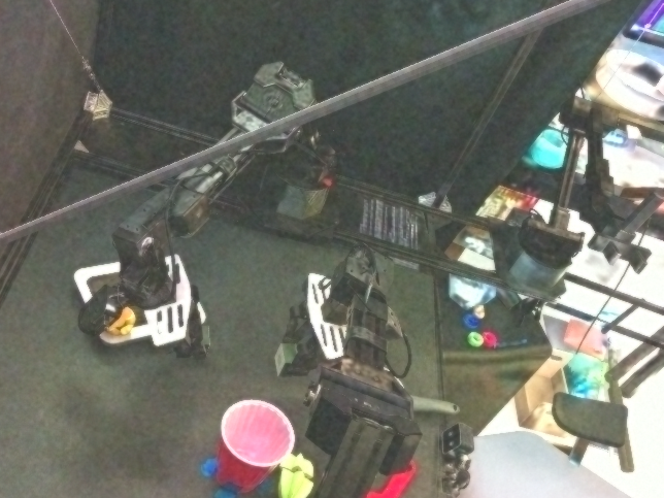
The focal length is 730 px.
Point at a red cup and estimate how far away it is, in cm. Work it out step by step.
Position in the image: (244, 445)
Edge pixels: (218, 442), (273, 470)
Apparent size = √((273 - 218)² + (470 - 442)²) = 62 px
Real size ≈ 8.1 cm
Distance = focal length · real size / apparent size = 730 · 8.1 / 62 = 95.4 cm
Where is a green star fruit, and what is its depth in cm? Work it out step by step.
Position in the image: (295, 493)
Edge pixels: (278, 487), (309, 492)
Apparent size = √((309 - 278)² + (492 - 487)²) = 31 px
Real size ≈ 4.4 cm
Distance = focal length · real size / apparent size = 730 · 4.4 / 31 = 103.6 cm
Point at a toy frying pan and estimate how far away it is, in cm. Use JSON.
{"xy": [420, 405], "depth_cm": 118.0}
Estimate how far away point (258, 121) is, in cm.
103.4
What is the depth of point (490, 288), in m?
1.708
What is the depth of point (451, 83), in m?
1.394
